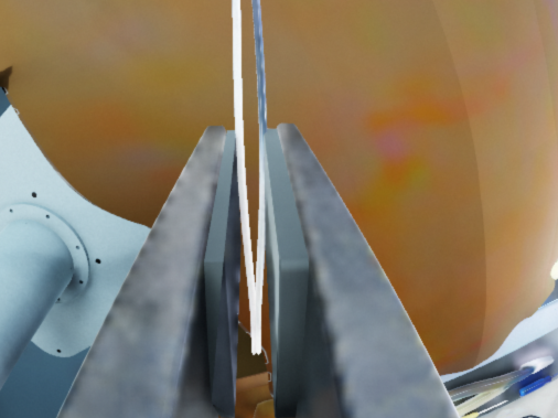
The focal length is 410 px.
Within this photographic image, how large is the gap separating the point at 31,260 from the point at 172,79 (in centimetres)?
57.0

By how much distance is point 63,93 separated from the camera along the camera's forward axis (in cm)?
24.1

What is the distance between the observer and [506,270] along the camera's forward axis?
0.28 m

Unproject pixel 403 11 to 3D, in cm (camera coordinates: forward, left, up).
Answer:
(20.6, -7.3, 11.0)

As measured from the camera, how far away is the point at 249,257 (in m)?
0.10

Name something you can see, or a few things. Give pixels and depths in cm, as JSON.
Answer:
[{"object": "thin tweezers", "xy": [260, 83], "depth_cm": 7.8}]

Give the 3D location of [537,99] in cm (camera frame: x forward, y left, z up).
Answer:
(23.2, -17.7, 7.0)

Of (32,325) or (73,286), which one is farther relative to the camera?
(73,286)

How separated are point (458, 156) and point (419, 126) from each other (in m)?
0.03

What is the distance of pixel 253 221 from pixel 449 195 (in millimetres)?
133

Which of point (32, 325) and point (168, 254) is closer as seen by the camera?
point (168, 254)

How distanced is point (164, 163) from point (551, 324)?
455 millimetres

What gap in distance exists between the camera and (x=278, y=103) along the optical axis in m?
0.23

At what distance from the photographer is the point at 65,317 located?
82.6cm

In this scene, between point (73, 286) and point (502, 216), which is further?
point (73, 286)

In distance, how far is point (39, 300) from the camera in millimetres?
607

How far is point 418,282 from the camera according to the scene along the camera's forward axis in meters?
0.29

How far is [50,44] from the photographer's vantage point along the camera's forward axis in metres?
0.22
